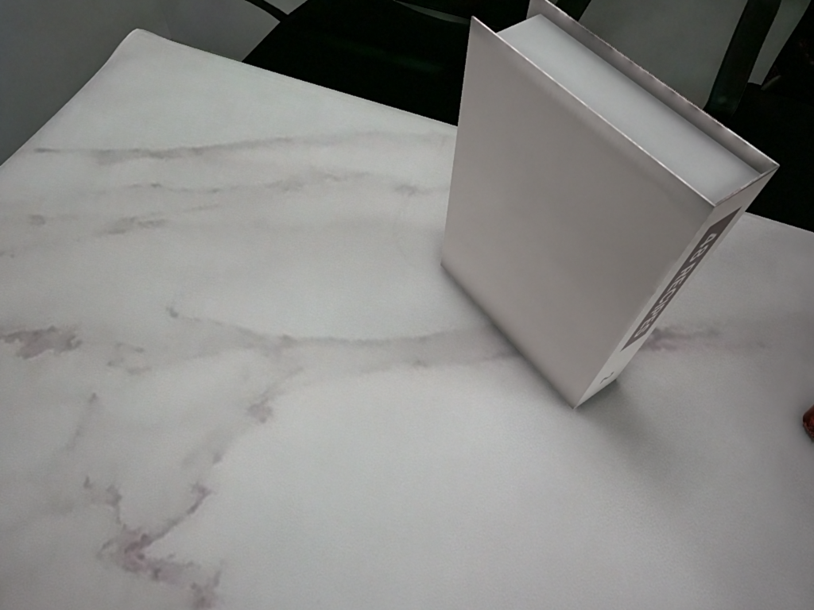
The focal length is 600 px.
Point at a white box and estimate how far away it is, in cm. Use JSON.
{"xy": [577, 127], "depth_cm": 27.7}
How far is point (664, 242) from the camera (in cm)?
26.9
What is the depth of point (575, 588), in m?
0.36
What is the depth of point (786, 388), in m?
0.43
